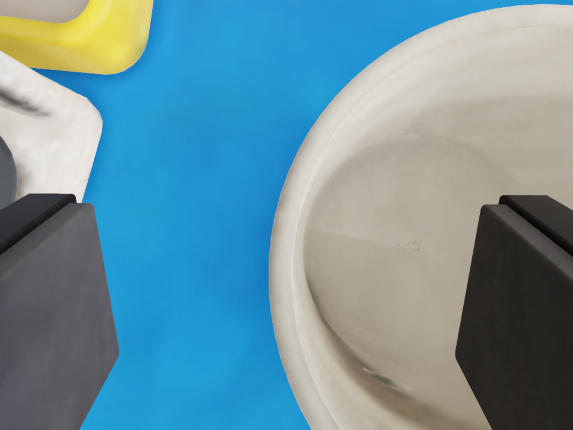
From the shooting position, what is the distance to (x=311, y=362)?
0.067 metres

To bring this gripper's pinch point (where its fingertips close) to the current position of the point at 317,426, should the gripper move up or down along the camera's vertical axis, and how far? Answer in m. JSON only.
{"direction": "down", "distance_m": 0.016}

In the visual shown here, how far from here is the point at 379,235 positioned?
0.153 meters

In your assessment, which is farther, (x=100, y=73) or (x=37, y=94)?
(x=100, y=73)

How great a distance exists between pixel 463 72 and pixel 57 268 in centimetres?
7.7

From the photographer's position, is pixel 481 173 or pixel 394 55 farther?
pixel 481 173

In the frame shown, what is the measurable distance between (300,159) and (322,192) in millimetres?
90

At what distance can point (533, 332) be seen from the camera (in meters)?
0.048

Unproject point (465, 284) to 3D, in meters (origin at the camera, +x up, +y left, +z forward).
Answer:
(-0.024, -0.061, 0.149)

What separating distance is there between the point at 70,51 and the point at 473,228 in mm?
145

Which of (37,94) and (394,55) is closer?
(394,55)

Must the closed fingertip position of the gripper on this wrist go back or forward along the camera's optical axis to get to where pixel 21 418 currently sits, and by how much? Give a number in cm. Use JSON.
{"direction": "back", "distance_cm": 2.2}

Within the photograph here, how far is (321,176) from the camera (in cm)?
12.2

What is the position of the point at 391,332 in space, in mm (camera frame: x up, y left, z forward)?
(-40, -36, 150)

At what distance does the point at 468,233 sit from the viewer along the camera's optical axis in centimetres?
15.0

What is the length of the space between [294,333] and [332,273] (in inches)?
3.78

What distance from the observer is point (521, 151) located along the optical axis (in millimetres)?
124

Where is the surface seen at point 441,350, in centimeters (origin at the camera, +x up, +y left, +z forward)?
(-4.6, -5.2, 14.8)

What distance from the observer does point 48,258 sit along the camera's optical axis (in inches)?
1.98

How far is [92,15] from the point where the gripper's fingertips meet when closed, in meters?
0.114

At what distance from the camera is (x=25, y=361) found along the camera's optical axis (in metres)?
0.046

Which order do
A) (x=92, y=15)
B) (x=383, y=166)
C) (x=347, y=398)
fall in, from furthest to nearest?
(x=383, y=166) → (x=92, y=15) → (x=347, y=398)

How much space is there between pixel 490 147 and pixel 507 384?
0.099m

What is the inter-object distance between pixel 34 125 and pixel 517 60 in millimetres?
157

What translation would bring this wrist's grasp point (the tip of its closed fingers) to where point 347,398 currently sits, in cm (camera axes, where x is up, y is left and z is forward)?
(-2.4, -1.1, 1.5)

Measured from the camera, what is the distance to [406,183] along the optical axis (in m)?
0.153

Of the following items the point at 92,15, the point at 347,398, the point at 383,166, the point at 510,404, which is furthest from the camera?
the point at 383,166
